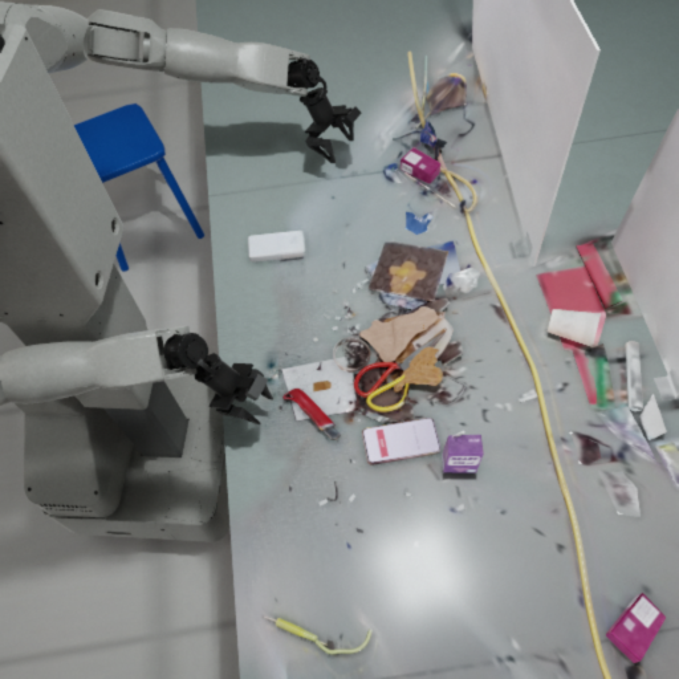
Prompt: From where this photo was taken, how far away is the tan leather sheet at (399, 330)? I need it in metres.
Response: 1.49

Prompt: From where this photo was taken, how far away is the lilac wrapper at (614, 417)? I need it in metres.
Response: 1.39

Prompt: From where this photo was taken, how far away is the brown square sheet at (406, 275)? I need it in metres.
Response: 1.57

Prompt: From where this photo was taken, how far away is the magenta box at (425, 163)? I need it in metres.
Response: 1.74

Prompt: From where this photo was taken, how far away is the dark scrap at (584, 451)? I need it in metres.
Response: 1.36

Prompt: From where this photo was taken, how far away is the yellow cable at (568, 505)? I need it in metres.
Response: 1.30

